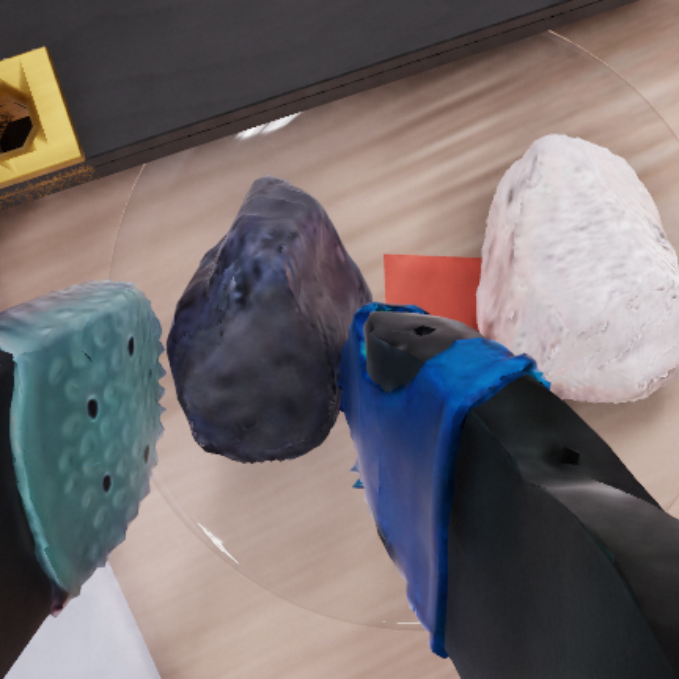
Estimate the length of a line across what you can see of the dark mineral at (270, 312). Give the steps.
Real span ≈ 3.1 cm
Edge pixels: (228, 458), (306, 192)
Span in the image = √((306 - 228)² + (458 - 192)²) = 277 px
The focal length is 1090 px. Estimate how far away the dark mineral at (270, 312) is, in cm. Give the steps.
Depth = focal length · real span / span in the image = 1090 · 3.1 / 277 = 12.2 cm
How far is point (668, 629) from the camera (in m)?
0.058
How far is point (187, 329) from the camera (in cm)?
11.9
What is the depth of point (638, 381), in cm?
15.2
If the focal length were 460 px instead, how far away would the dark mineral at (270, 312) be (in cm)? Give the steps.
Depth = focal length · real span / span in the image = 460 · 3.1 / 277 = 5.1 cm
